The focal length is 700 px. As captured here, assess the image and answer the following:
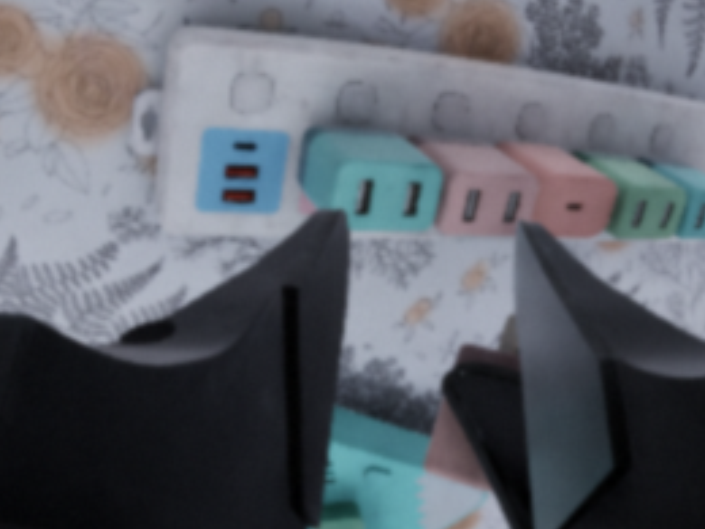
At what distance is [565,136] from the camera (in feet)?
1.00

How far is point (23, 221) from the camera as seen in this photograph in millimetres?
274

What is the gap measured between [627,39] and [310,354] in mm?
293

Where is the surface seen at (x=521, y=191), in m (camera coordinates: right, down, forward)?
(0.063, -0.027, 0.254)

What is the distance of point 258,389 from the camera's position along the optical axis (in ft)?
0.29

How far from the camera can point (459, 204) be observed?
24.8 centimetres

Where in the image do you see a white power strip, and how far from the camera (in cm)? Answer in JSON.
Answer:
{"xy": [215, 172], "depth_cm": 26.1}

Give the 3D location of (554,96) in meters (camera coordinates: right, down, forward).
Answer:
(0.089, -0.075, 0.294)

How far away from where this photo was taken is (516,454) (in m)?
0.20

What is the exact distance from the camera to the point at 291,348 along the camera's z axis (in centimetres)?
10.3

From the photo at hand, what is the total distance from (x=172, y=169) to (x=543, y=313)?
7.11 inches

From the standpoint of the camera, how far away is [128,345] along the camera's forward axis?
78mm

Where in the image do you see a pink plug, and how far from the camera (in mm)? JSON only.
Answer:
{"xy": [481, 210], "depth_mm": 252}

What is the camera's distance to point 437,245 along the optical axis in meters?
0.35

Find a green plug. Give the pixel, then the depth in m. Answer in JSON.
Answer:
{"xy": [641, 193], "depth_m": 0.275}

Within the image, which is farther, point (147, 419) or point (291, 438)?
point (291, 438)

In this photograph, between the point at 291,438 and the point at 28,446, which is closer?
the point at 28,446

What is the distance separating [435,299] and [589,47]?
0.15 metres

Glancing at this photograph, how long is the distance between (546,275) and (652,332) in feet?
0.09
